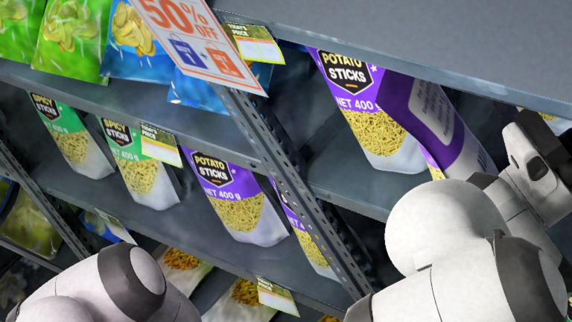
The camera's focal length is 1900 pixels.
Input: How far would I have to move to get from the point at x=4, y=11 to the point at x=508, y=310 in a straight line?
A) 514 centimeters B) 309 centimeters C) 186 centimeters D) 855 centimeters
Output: C) 186 centimeters
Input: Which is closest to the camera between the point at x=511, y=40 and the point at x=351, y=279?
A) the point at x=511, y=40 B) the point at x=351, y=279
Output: A) the point at x=511, y=40
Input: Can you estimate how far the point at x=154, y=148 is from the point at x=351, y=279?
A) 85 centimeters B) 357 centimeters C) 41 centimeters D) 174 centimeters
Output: C) 41 centimeters
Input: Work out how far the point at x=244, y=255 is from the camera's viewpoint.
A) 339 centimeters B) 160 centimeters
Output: A) 339 centimeters
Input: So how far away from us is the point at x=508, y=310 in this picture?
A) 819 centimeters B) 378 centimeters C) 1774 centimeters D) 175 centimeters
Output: D) 175 centimeters
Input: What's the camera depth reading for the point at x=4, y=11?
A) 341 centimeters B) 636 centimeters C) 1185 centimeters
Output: A) 341 centimeters
